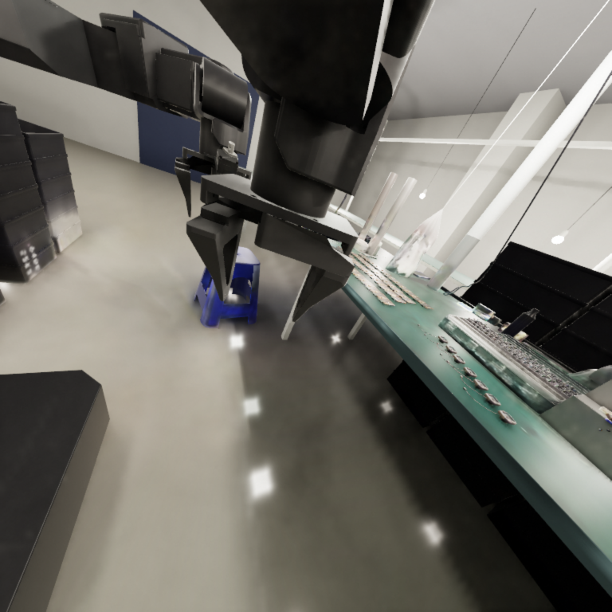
**Camera distance of pixel (155, 483) (metres)? Round it.**
0.67

**Checking: how far is the white plastic bag at (428, 235) from my camera right now (metres)? Round it.**
0.98

**Can you tell how far the blue stool at (213, 314) is from the camera (metres)? Round it.**
1.27

**Please compute the straight-line distance between the white plastic bag at (428, 235) and the blue stool at (213, 314). Use metres. Round it.**
1.28

**Report the depth value at pixel (495, 273). Use metres. Round it.**
1.03

**Pixel (281, 393): how much farther than pixel (353, 535) (metres)? Round it.**
0.37

